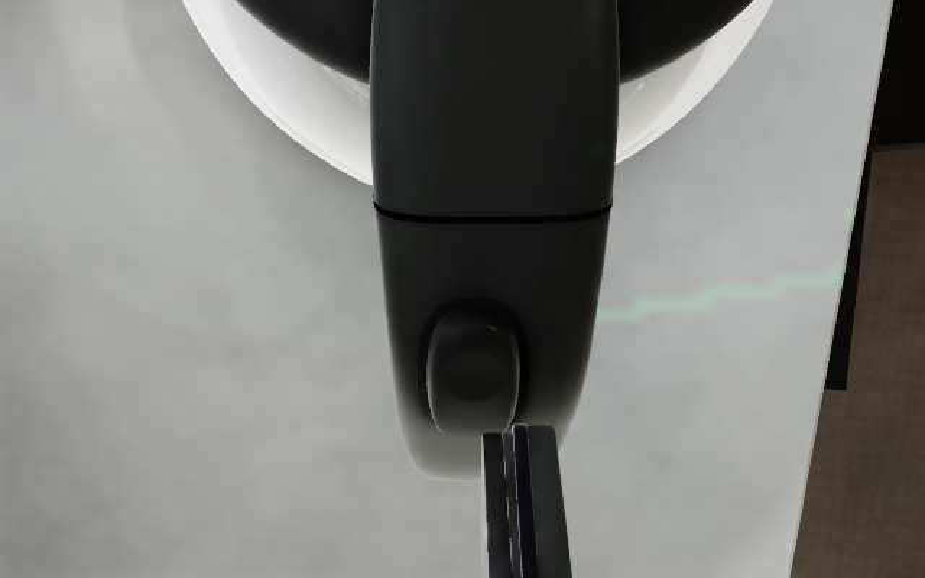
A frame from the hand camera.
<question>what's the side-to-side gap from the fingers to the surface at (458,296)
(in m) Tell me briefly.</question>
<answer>0.008 metres left, approximately.</answer>
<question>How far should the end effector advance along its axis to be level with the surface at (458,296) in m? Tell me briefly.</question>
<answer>Estimated 0.020 metres.</answer>
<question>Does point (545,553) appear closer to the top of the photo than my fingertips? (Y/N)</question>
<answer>N.</answer>
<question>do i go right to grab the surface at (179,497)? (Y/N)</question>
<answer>N</answer>
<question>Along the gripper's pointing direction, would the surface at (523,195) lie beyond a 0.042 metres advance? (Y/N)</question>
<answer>N</answer>
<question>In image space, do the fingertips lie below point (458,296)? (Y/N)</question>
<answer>Y.</answer>
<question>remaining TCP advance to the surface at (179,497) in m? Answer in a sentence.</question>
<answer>It's 0.140 metres.</answer>
